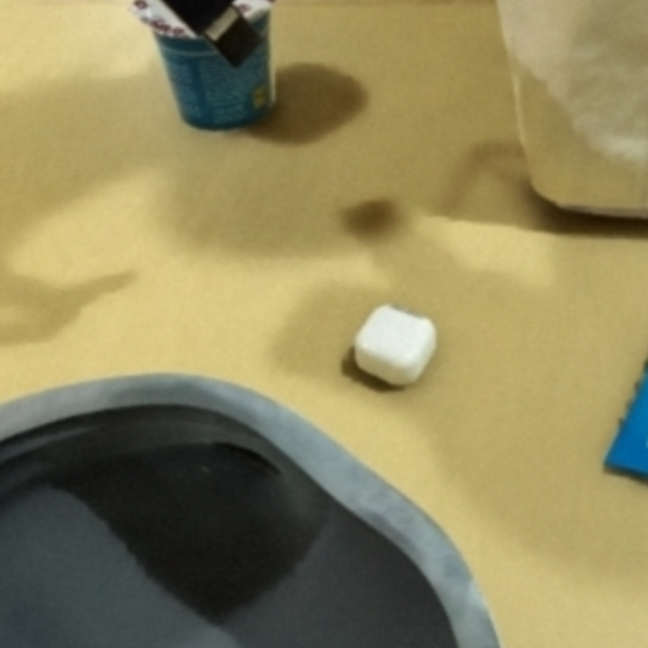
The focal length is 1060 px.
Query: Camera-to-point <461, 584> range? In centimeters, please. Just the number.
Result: 34
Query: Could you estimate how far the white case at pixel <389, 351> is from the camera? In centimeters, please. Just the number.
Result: 56
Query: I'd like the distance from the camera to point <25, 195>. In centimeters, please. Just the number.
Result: 73
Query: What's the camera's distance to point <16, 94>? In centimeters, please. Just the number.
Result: 82
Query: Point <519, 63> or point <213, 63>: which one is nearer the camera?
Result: point <519, 63>
